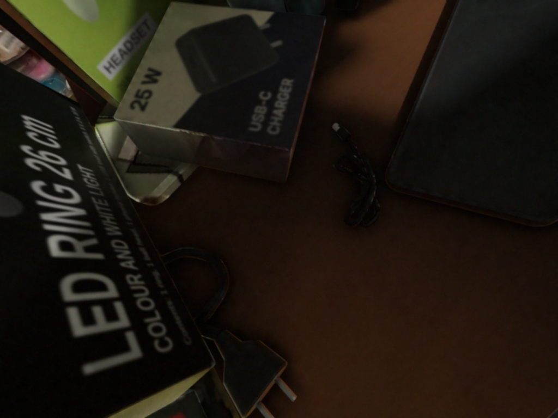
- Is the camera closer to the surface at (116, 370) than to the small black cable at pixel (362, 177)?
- yes
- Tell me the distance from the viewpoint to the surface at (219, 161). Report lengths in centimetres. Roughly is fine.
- 17 cm
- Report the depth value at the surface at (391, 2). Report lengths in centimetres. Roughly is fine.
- 20 cm
